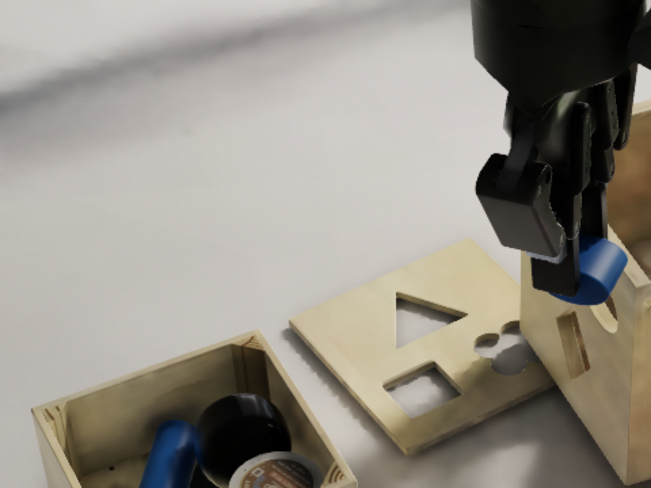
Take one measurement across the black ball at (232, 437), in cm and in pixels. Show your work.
True span ≈ 5.1 cm
Endpoints: (196, 458), (280, 411)
Apparent span = √((280 - 196)² + (458 - 411)²) = 96 px
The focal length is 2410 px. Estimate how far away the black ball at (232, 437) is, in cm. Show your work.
Depth = focal length · true span / apparent span = 2410 · 5.1 / 96 = 128.0 cm
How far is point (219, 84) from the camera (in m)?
1.599
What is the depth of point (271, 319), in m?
1.420
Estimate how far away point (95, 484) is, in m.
1.318
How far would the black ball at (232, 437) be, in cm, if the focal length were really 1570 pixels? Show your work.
Depth = focal length · true span / apparent span = 1570 · 5.1 / 96 = 83.4 cm
